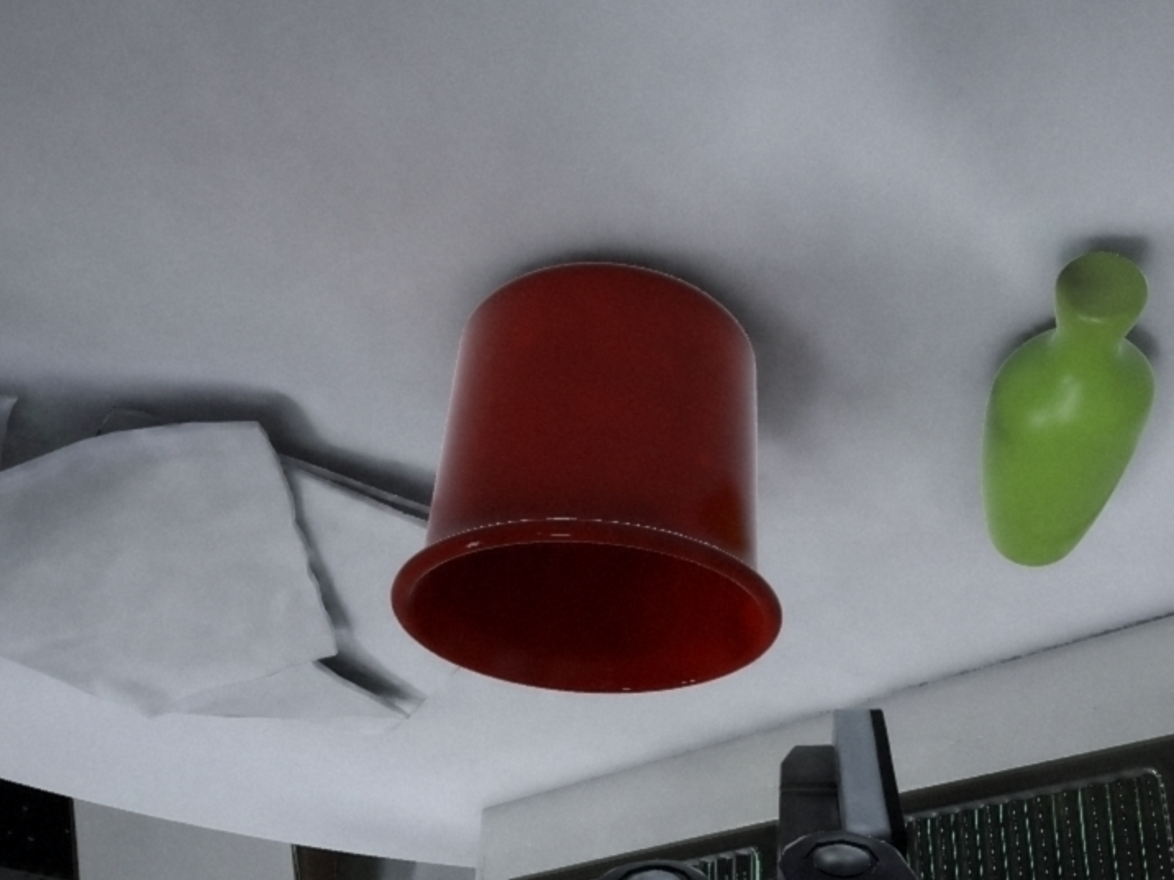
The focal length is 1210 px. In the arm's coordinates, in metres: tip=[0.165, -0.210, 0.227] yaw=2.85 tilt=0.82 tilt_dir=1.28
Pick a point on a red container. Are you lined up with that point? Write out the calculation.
Red container: pixel (618, 431)
Going straight down, the gripper lands at: (951, 12)
Error right in the image ≈ -0.068 m
Error up in the image ≈ -0.064 m
Image right, in the arm's axes = (cos(yaw), sin(yaw)) = (cos(2.85), sin(2.85)) = (-0.958, 0.287)
Image up, in the arm's axes = (-sin(yaw), cos(yaw)) = (-0.287, -0.958)
Move = error right × image right + error up × image up = -0.068 × (-0.958, 0.287) + (-0.064) × (-0.287, -0.958) = (0.084, 0.042) m
Target = tip + move = (0.165, -0.210) + (0.084, 0.042) = (0.249, -0.168) m
Distance to move = √(0.084² + 0.042²) = 0.094 m
Lined up (within 0.02 m)? 0.094 ≥ 0.02, so no
